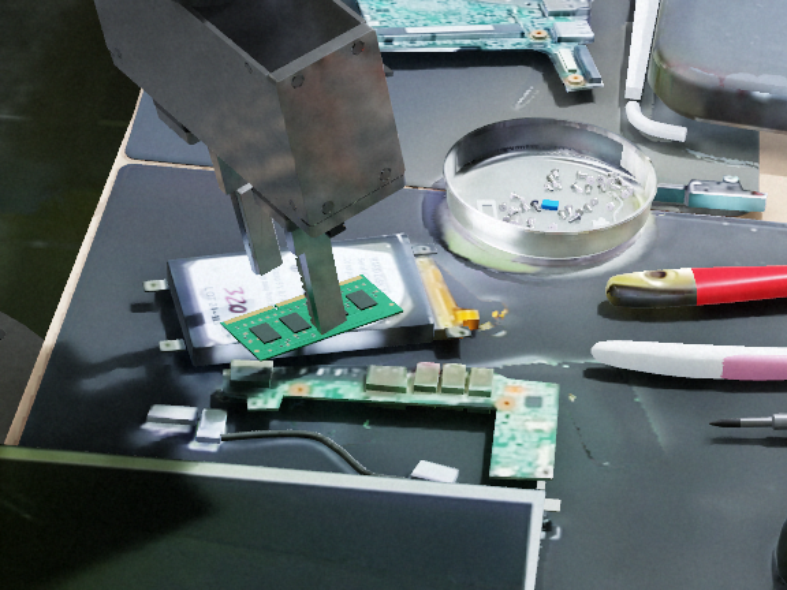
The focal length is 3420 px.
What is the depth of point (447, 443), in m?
1.319
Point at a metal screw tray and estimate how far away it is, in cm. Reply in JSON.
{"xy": [477, 155], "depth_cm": 148.1}
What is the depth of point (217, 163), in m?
1.321
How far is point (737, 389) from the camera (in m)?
1.360
